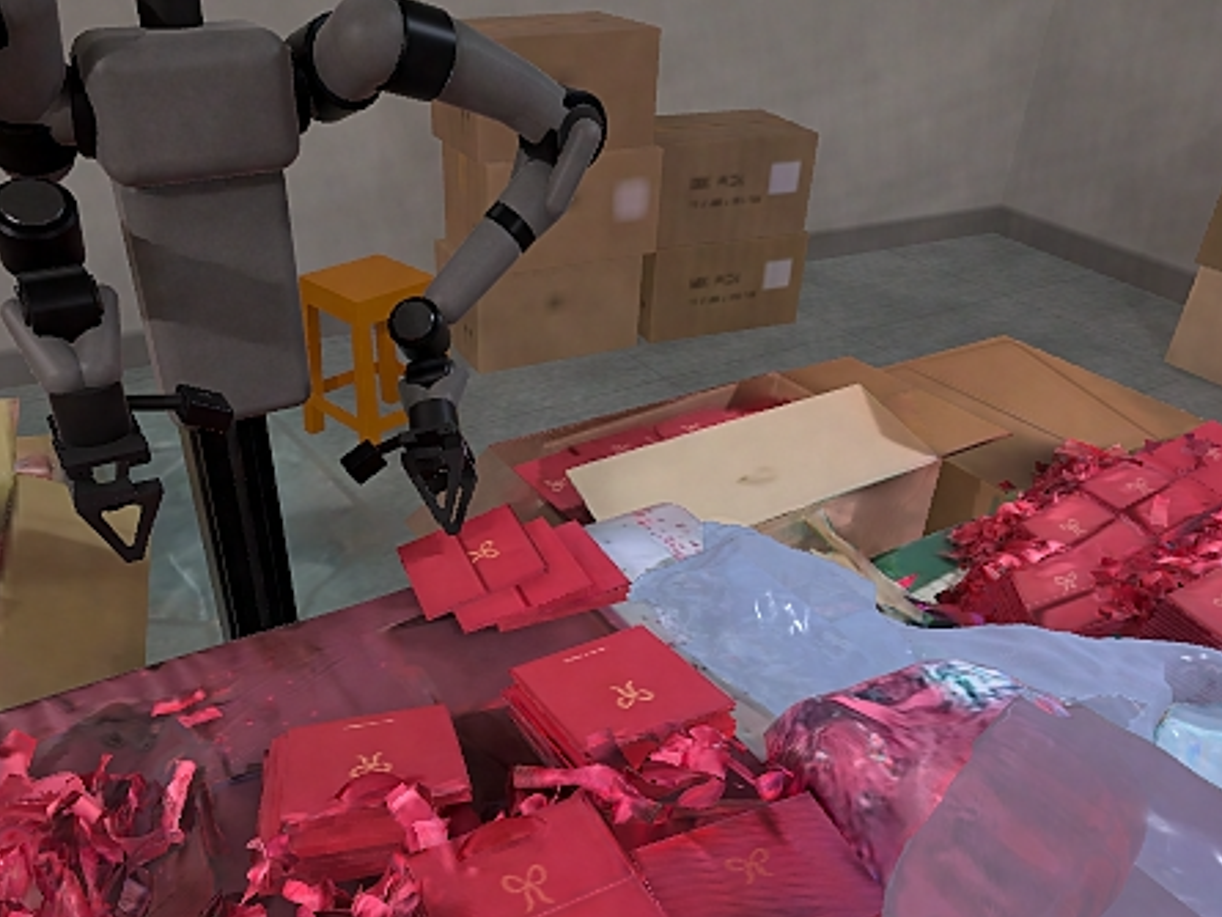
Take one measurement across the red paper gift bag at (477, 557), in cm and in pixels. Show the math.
Physical span: about 13.8 cm
Edges: (412, 584), (529, 537)
Span in pixels = sqrt((529 - 412)^2 + (584 - 537)^2) = 126 px
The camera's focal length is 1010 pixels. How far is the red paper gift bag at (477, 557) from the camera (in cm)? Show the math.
Distance = focal length * physical span / span in pixels = 1010 * 13.8 / 126 = 110.6 cm
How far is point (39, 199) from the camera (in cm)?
77.3
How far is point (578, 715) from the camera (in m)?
0.86
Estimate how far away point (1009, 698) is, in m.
0.77
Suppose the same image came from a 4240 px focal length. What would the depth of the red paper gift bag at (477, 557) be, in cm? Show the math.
Distance = focal length * physical span / span in pixels = 4240 * 13.8 / 126 = 464.4 cm
